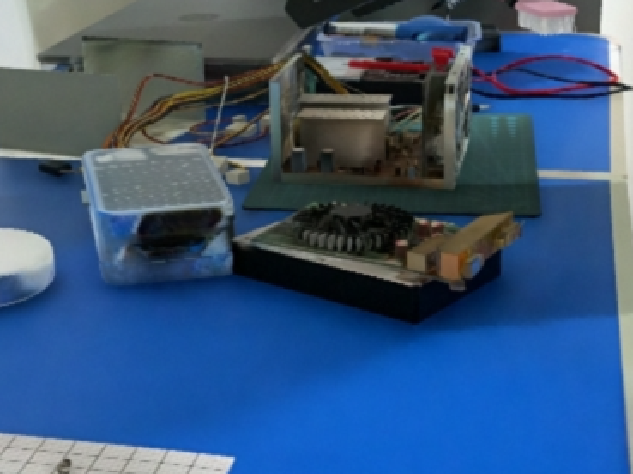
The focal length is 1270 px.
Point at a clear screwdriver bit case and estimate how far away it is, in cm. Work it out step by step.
Pixel: (167, 220)
Opposite edges: (91, 219), (232, 206)
Size in pixels = √((232 − 91)² + (219 − 206)²) = 142 px
True size ≈ 9.0 cm
Distance from the camera = focal length × true size ÷ size in pixels = 1270 × 9.0 ÷ 142 = 80.5 cm
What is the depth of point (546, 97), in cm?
124.0
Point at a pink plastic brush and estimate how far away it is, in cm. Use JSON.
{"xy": [549, 14], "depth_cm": 93.1}
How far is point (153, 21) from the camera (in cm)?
144.5
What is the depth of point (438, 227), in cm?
78.9
